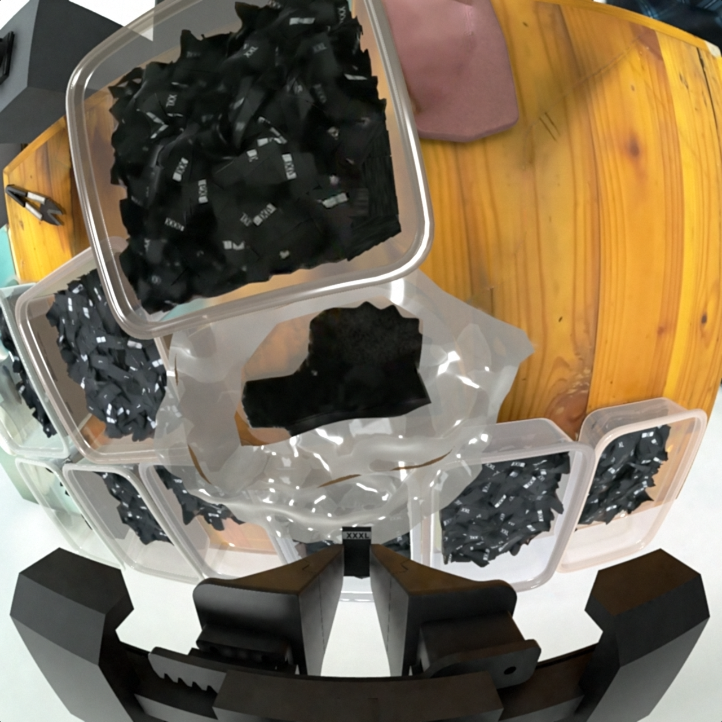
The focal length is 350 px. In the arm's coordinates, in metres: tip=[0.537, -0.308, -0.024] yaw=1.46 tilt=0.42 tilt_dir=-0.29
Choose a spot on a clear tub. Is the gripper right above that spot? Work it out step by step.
Clear tub: at (74, 421)
Spot straight below the gripper: (368, 470)
Error right in the image ≈ -0.262 m
Error up in the image ≈ -0.014 m (as if seen from straight overhead; perspective puts the point's pixel above the landing spot)
Image right, in the arm's axes = (cos(yaw), sin(yaw)) = (cos(1.46), sin(1.46)) = (0.111, 0.994)
Image up, in the arm's axes = (-sin(yaw), cos(yaw)) = (-0.994, 0.111)
Move = error right * image right + error up * image up = -0.262 * (0.111, 0.994) + (-0.014) * (-0.994, 0.111) = (-0.015, -0.262) m
Goal = tip + move = (0.537, -0.308) + (-0.015, -0.262) = (0.522, -0.570) m
Length of the move = sqrt((-0.015)^2 + (-0.262)^2) = 0.262 m
Lined up (within 0.02 m)? 0.262 >= 0.02, so no
